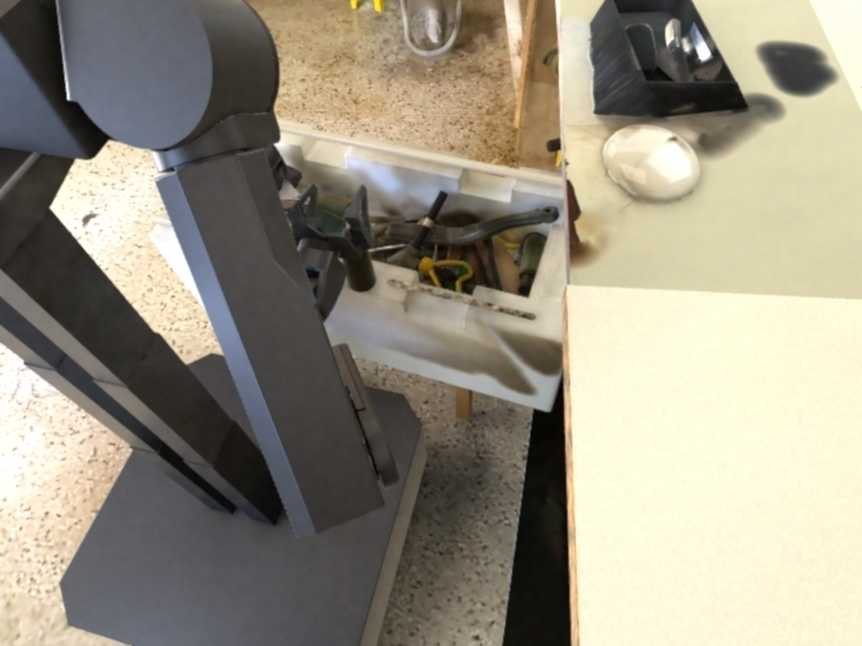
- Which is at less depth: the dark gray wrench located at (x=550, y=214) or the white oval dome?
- The white oval dome
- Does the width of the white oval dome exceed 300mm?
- No
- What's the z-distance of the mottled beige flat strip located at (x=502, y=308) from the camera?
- Around 920mm
